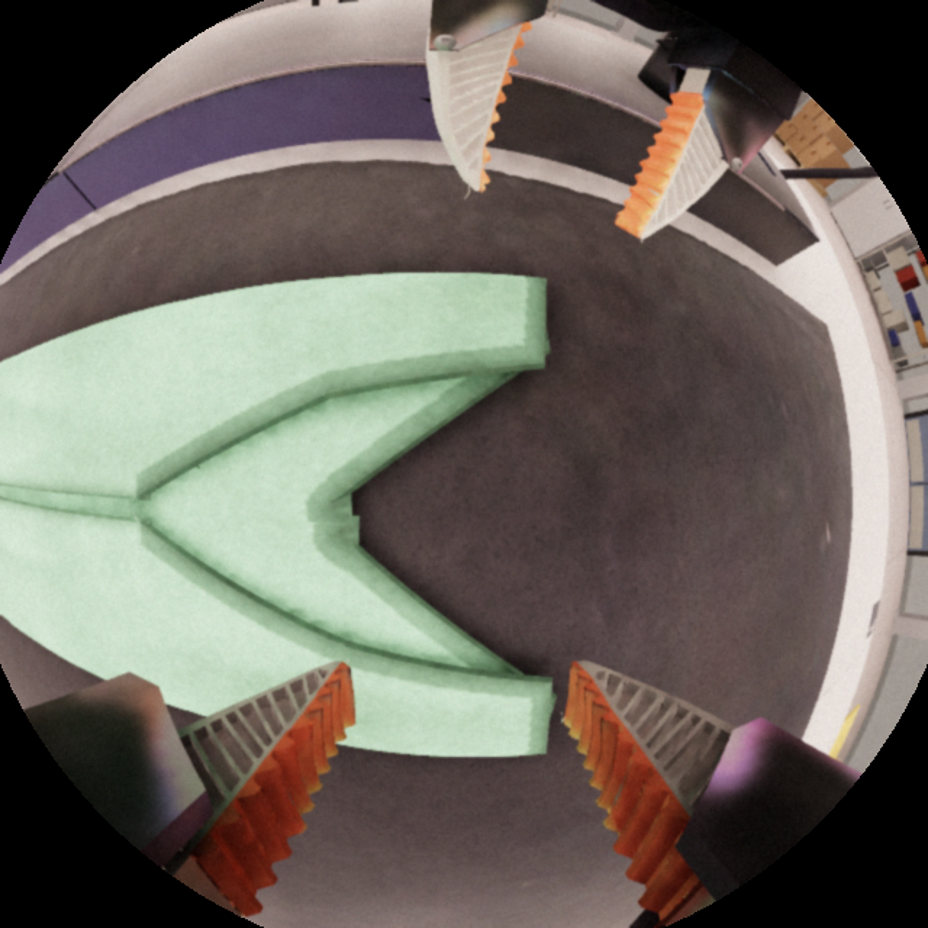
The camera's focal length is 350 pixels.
Is the surface at 509,99 positioned less than 10 centimetres from the arm's fingertips?
Answer: No
How far forward along the gripper's pointing direction does the surface at 512,795 sit relative to the gripper's fingertips? (Unit: centimeters) Number only.
Answer: 5.2
Which side of the fingers is the surface at 512,795 on, and how far over? (Unit: centimeters)
Answer: 2.3 to the right
fingertips—the surface at 577,367 distance? (Unit: centimeters) Number only.
Answer: 11.1
